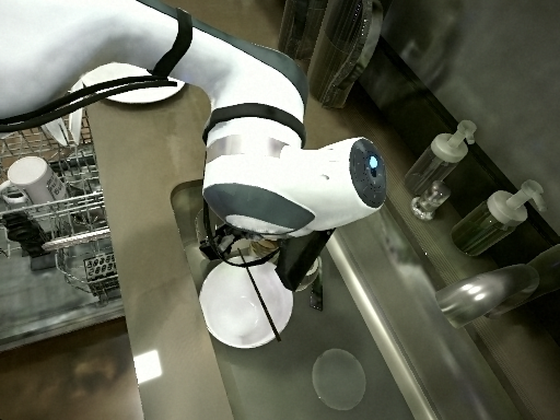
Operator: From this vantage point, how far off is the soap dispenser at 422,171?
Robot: 25.3 inches
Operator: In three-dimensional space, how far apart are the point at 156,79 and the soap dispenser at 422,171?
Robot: 19.9 inches
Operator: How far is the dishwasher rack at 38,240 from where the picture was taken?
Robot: 28.9 inches
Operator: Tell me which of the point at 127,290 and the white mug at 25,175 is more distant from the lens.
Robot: the white mug at 25,175
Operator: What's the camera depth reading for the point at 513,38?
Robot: 21.6 inches
